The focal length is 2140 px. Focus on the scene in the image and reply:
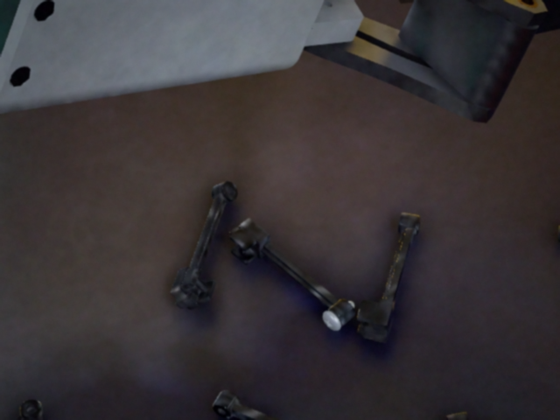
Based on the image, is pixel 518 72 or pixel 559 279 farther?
pixel 518 72

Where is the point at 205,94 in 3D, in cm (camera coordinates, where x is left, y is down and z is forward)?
(2.6, -4.0, 73.8)

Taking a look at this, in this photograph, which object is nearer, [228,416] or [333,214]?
[228,416]

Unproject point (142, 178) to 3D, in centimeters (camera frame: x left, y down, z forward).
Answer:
(4.6, -1.0, 71.6)

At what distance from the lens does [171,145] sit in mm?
724

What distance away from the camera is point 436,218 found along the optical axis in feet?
2.302

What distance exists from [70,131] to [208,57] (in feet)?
0.804

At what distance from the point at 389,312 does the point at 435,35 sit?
0.154m

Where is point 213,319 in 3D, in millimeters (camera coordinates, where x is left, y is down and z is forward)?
(21, 35, 680)

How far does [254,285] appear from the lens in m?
0.688

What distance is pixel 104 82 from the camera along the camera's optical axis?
471 millimetres

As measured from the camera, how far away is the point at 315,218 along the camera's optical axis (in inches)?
27.69

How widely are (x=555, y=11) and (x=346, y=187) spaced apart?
0.505 feet

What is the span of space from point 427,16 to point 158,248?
19.2cm

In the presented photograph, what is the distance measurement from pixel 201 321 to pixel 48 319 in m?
0.049

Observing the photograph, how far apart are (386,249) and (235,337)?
0.193ft

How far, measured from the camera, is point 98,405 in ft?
2.173

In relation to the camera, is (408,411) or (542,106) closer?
(408,411)

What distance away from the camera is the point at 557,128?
28.46 inches

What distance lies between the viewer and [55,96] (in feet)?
1.519

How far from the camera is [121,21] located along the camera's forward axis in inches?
18.16

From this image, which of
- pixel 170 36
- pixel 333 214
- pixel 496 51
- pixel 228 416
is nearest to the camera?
pixel 170 36

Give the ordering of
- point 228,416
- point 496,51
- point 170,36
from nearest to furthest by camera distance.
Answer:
point 170,36 → point 496,51 → point 228,416
